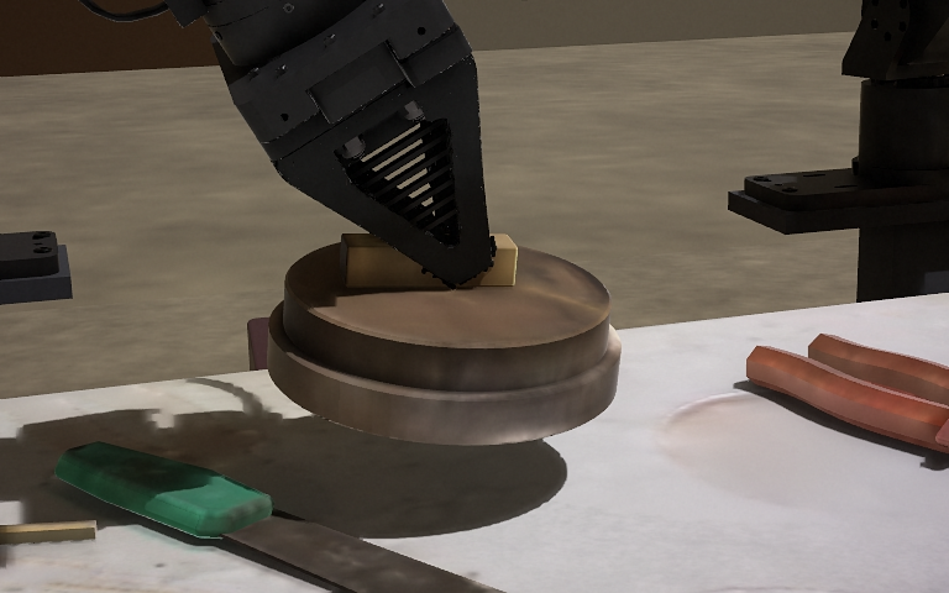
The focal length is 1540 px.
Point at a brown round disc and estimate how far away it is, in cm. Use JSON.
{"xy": [378, 302], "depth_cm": 48.8}
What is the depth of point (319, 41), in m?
0.438
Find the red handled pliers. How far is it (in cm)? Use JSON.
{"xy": [879, 400], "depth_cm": 55.2}
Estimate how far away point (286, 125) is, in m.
0.429
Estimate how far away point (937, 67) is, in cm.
93.9
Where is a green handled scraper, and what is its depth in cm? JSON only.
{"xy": [151, 481], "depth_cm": 50.1}
